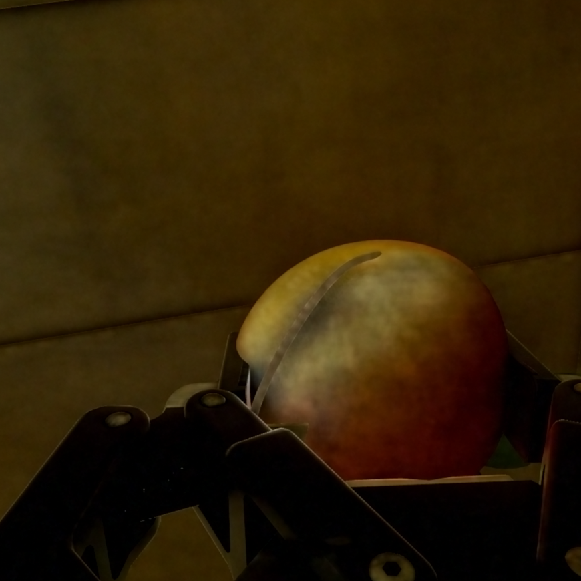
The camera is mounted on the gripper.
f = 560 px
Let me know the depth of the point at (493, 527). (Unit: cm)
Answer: approximately 8.3 cm
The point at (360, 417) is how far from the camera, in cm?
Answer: approximately 12.2 cm
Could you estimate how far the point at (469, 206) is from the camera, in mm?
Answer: approximately 200 mm
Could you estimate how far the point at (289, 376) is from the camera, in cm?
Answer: approximately 12.6 cm
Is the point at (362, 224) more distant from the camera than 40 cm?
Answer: no
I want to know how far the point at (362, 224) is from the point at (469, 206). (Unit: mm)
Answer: approximately 39 mm
